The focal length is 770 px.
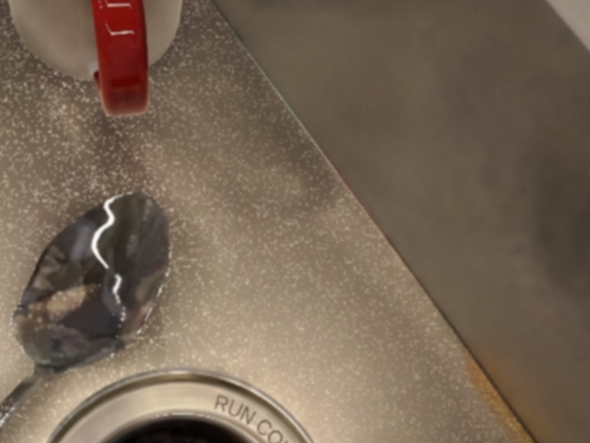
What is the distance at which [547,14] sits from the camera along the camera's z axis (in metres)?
0.211

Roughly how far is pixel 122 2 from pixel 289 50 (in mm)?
96

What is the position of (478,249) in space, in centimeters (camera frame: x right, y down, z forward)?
(6.6, 1.1, 28.6)

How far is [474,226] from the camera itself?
0.282m

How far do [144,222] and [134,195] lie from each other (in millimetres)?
12

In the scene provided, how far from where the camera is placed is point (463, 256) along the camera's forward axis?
296 mm

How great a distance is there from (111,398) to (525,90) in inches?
7.33

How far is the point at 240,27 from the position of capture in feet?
1.156

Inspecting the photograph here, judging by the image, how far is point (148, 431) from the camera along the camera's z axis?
0.322 m

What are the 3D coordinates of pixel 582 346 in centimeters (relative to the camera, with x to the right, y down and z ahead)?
(9.5, 4.2, 26.5)

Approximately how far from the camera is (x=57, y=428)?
0.286 meters

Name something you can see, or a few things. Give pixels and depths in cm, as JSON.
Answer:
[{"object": "silver spoon", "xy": [126, 252], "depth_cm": 30.8}]

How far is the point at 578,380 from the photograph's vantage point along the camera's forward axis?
0.903 feet

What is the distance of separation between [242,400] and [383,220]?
9.6 cm

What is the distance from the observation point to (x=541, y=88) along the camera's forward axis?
0.739 feet
